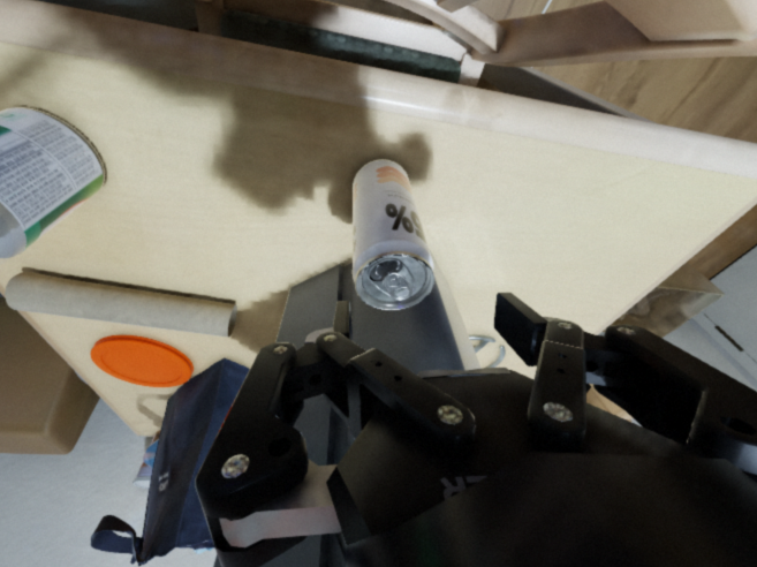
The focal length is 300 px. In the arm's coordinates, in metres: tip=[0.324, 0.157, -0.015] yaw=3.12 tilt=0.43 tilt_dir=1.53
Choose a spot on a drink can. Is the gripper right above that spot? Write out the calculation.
Drink can: at (381, 282)
Going straight down, the gripper lands at: (411, 267)
Offset right in the picture ≈ -0.020 m
Offset up in the picture ≈ -0.014 m
Picture right, in the arm's axes = (cos(yaw), sin(yaw)) = (cos(3.12), sin(3.12)) = (-1.000, 0.022)
Picture up, in the arm's axes = (-sin(yaw), cos(yaw)) = (-0.022, -1.000)
Move = offset right * picture right + offset up * picture up = -0.020 * (-1.000, 0.022) + (-0.014) * (-0.022, -1.000) = (0.020, 0.014) m
Goal = tip + move = (0.324, 0.157) + (0.020, 0.014) = (0.344, 0.171) m
Length of the move = sqrt(0.020^2 + 0.014^2) = 0.024 m
Lined up (within 0.02 m)? 0.024 >= 0.02, so no
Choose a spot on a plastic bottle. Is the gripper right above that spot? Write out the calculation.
Plastic bottle: at (21, 156)
Going straight down, the gripper lands at: (411, 267)
Offset right in the picture ≈ -0.276 m
Offset up in the picture ≈ 0.057 m
Picture right, in the arm's axes = (cos(yaw), sin(yaw)) = (cos(3.12), sin(3.12)) = (-1.000, 0.022)
Picture up, in the arm's axes = (-sin(yaw), cos(yaw)) = (-0.022, -1.000)
Move = offset right * picture right + offset up * picture up = -0.276 * (-1.000, 0.022) + 0.057 * (-0.022, -1.000) = (0.275, -0.063) m
Goal = tip + move = (0.324, 0.157) + (0.275, -0.063) = (0.599, 0.094) m
Length of the move = sqrt(0.275^2 + (-0.063)^2) = 0.282 m
Lined up (within 0.02 m)? 0.282 >= 0.02, so no
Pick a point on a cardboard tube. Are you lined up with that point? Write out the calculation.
Cardboard tube: at (52, 289)
Going straight down, the gripper lands at: (411, 267)
Offset right in the picture ≈ -0.410 m
Offset up in the picture ≈ -0.111 m
Picture right, in the arm's axes = (cos(yaw), sin(yaw)) = (cos(3.12), sin(3.12)) = (-1.000, 0.022)
Picture up, in the arm's axes = (-sin(yaw), cos(yaw)) = (-0.022, -1.000)
Move = offset right * picture right + offset up * picture up = -0.410 * (-1.000, 0.022) + (-0.111) * (-0.022, -1.000) = (0.412, 0.102) m
Goal = tip + move = (0.324, 0.157) + (0.412, 0.102) = (0.736, 0.259) m
Length of the move = sqrt(0.412^2 + 0.102^2) = 0.424 m
Lined up (within 0.02 m)? 0.424 >= 0.02, so no
